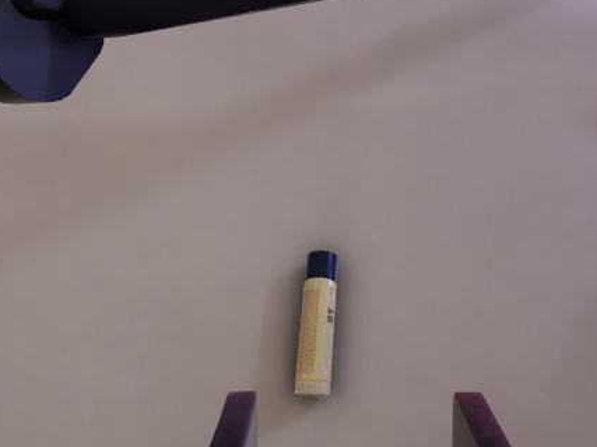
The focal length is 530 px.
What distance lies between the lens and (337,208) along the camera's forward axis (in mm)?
296

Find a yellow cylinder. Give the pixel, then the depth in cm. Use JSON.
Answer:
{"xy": [311, 326], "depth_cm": 25.3}

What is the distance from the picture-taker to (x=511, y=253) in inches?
11.05

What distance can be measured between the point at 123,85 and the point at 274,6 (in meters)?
0.327

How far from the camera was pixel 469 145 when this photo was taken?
31.0 centimetres

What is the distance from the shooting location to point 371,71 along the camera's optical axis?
1.105 ft

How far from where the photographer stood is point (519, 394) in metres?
0.251

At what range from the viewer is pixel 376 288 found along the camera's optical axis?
27.6cm

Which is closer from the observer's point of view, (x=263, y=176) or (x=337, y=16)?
(x=263, y=176)

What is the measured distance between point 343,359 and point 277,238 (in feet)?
0.239

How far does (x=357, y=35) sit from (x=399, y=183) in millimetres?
119

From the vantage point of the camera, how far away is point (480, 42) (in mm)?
344

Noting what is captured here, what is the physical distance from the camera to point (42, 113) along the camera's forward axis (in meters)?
0.332

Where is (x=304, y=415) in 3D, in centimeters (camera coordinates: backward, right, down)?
(-25.2, 0.4, 8.7)

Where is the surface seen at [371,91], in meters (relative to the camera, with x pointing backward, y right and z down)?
(-0.330, 0.048, -0.086)

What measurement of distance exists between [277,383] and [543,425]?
125 mm
